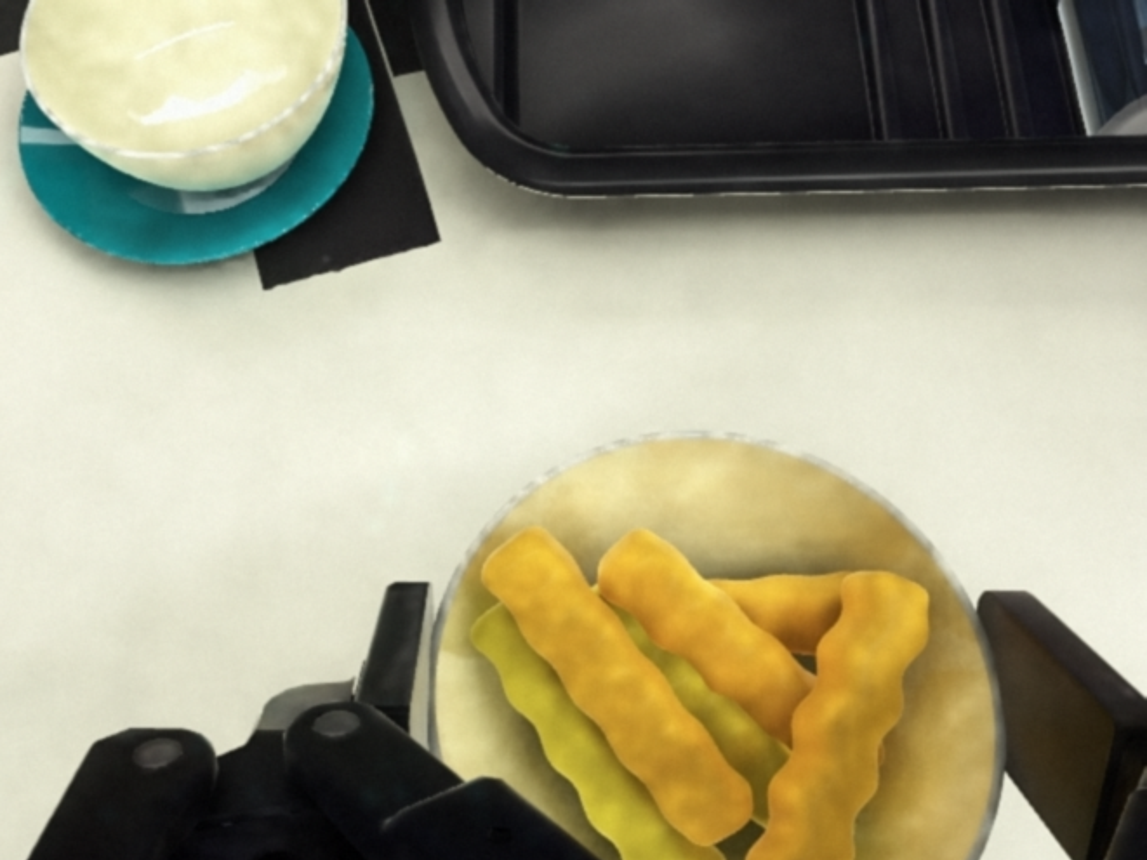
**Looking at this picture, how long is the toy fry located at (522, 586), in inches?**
2.2

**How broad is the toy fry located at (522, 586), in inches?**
0.5

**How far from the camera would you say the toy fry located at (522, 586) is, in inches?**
5.9

